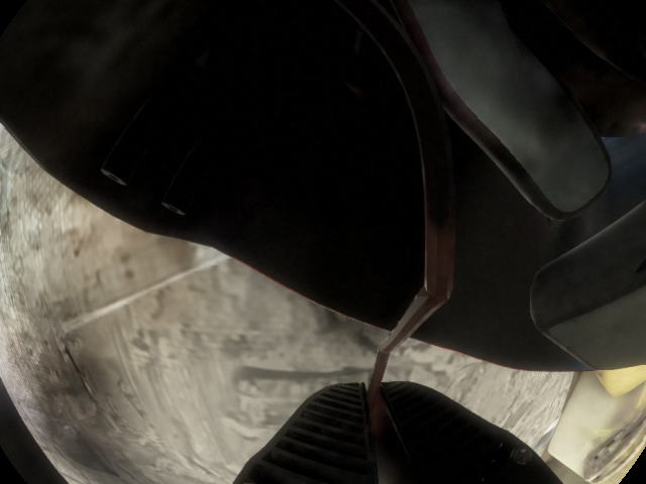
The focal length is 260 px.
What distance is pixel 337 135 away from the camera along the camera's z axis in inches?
2.72

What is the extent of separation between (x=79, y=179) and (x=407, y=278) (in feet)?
0.30

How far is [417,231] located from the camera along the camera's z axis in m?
0.08

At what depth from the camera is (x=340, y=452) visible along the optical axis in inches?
1.53

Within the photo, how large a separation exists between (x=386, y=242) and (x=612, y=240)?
0.07 m

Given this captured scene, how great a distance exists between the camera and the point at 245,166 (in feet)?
0.21

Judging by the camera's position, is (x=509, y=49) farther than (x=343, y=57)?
No

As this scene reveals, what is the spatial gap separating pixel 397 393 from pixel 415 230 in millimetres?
47

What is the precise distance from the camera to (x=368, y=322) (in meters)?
0.08

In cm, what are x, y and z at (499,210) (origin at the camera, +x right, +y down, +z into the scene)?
(6.4, -1.2, 8.1)

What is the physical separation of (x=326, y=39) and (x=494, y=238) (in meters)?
0.09

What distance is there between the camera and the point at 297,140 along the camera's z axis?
67 millimetres

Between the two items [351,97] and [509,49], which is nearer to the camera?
[509,49]

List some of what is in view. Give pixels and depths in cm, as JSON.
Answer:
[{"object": "wire", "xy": [440, 227], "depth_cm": 2.0}]

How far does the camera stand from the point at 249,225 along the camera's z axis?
0.216 ft

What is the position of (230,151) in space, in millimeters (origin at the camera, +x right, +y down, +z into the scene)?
(-24, -23, 63)

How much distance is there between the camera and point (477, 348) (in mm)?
80
